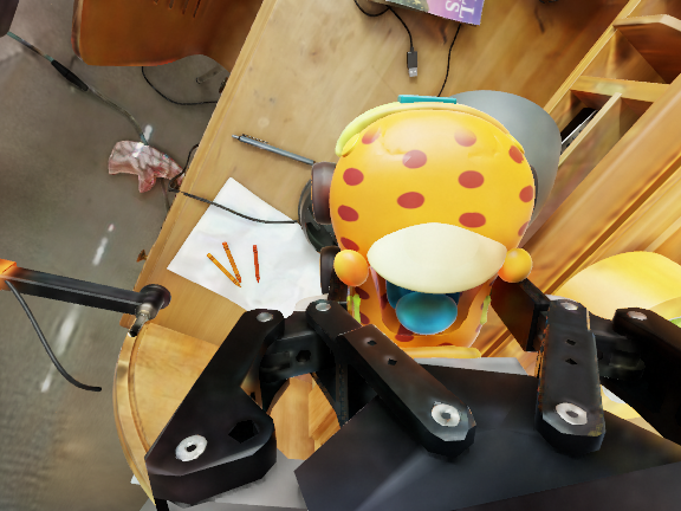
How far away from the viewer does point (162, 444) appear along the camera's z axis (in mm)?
71

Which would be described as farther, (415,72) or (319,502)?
(415,72)

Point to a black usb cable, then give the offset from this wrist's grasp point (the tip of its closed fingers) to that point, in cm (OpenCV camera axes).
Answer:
(412,66), offset (7.2, -29.6, 37.1)

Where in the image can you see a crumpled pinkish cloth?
(144, 157)

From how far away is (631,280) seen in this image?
217 mm

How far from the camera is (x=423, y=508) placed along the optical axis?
62 mm

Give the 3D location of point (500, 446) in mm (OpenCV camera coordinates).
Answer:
(32, 38, 71)

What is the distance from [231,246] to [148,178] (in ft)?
2.611

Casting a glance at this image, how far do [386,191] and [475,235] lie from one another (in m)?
0.036

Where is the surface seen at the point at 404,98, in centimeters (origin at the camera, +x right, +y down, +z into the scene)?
(2.6, -6.2, 14.3)

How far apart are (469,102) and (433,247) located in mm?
188

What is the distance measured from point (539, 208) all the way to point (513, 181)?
171 mm

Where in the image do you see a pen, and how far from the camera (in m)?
[251,142], 0.576 m

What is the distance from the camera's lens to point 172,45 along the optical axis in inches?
25.29

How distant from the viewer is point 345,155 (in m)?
0.135

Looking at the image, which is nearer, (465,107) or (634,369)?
(634,369)

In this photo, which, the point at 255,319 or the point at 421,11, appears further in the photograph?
the point at 421,11

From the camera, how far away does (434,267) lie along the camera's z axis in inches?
4.94

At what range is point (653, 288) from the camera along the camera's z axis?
0.679 feet

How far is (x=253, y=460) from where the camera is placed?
0.070 metres

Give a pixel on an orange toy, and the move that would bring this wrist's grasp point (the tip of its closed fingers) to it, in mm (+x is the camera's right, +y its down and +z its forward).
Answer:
[440, 180], offset (-3, -37, -47)
